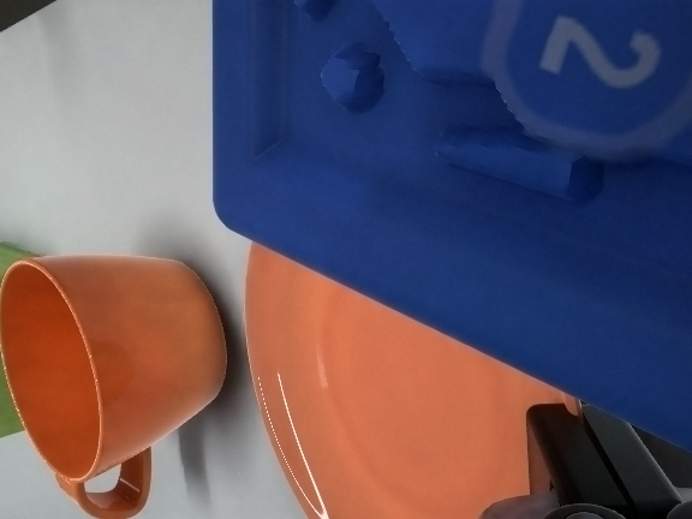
Of the surface at [201, 511] and the orange mug at [111, 350], nearest the camera position is the orange mug at [111, 350].
The distance between the camera and the surface at [106, 405] comes out to 235 millimeters.
The range from the camera to the surface at [410, 352] is 196 millimeters.
The depth at the surface at [7, 226] is 366 millimeters.
Straight-line distance, the surface at [574, 475] to the surface at [201, 511]: 181 millimeters.
Measured in 3D, the distance from the surface at [410, 352] to the orange mug at [111, 350] is 78 millimeters.
The camera is separated from the surface at [83, 5] by 289 millimeters.
Measured point to point, the surface at [83, 5] and the surface at [7, 226] are 109 millimeters apart.
